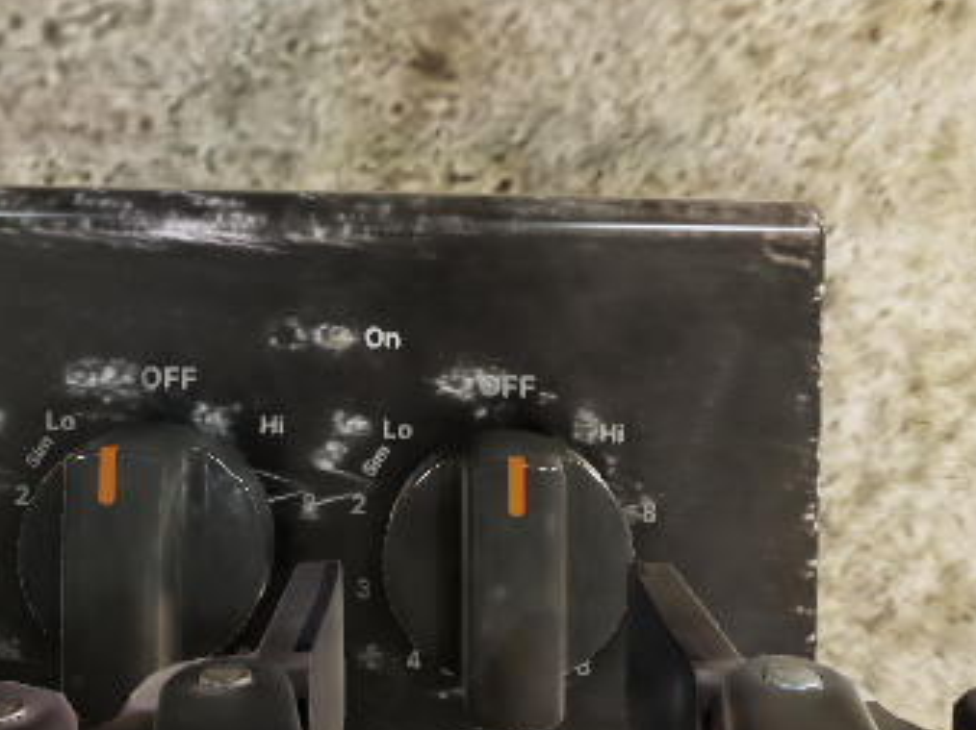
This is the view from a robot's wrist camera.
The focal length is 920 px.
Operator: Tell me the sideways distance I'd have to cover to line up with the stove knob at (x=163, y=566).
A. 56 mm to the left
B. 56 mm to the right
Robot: A
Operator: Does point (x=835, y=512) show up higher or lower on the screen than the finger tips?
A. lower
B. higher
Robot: B
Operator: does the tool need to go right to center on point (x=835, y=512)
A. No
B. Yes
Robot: B
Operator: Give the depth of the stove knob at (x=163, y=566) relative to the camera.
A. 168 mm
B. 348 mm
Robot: A
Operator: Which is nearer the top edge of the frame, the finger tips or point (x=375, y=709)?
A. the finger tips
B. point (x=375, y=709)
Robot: A
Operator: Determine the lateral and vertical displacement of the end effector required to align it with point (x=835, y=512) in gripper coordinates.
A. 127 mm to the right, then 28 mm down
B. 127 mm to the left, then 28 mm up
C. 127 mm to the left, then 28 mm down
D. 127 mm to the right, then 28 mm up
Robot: A
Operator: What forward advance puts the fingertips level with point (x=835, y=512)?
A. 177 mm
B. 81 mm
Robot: A
